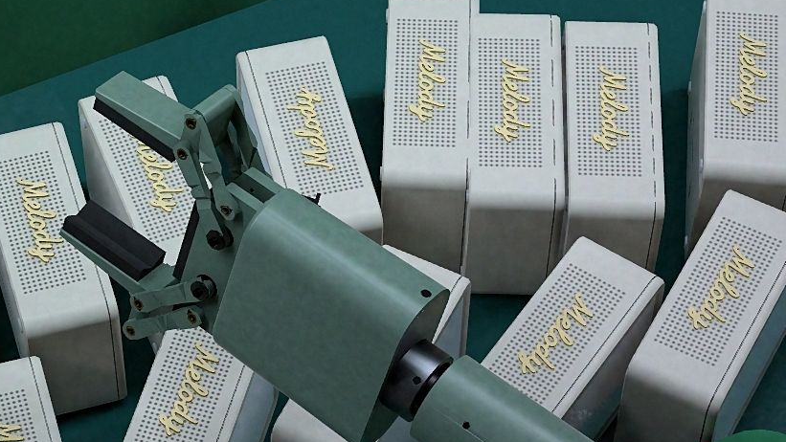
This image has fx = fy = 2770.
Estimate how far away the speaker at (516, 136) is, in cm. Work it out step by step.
Physical size ≈ 16.3 cm
Opposite edges: (510, 293), (521, 14)
Size in pixels = sqrt((521 - 510)^2 + (293 - 14)^2) = 279 px
Depth = focal length * physical size / size in pixels = 2770 * 16.3 / 279 = 161.8 cm
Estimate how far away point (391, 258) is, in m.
1.29
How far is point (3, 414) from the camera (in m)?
1.48
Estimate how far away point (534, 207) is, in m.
1.55
